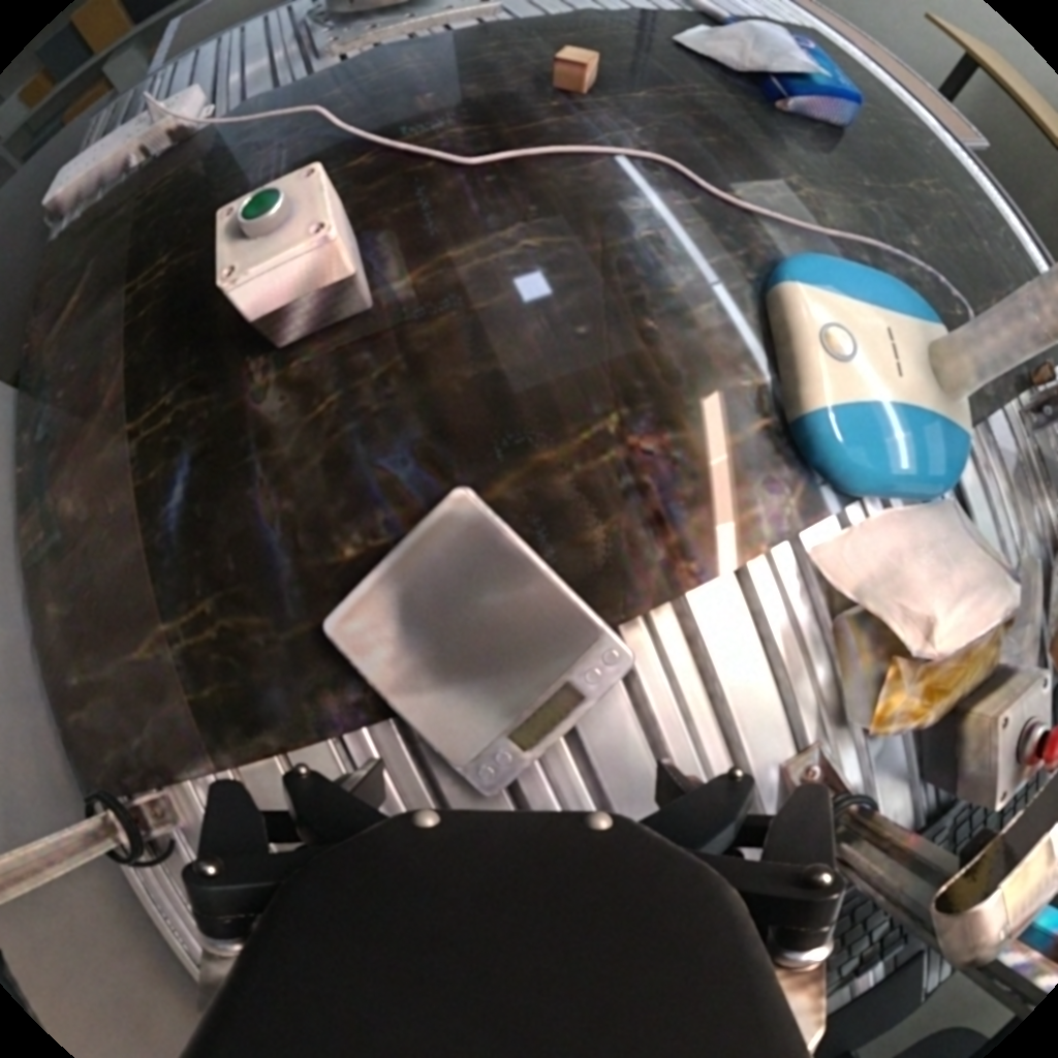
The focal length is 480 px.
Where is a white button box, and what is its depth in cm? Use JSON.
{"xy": [314, 249], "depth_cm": 19.6}
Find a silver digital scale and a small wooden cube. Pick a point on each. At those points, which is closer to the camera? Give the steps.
Silver digital scale: at (509, 685), depth ≈ 21.9 cm
Small wooden cube: at (581, 74), depth ≈ 27.4 cm
Compare the depths: 21.9 < 27.4
Closer to the camera: silver digital scale
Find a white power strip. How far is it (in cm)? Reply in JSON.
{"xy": [163, 136], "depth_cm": 28.2}
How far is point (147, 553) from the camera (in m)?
0.243
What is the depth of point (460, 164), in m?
0.280
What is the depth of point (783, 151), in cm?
28.9
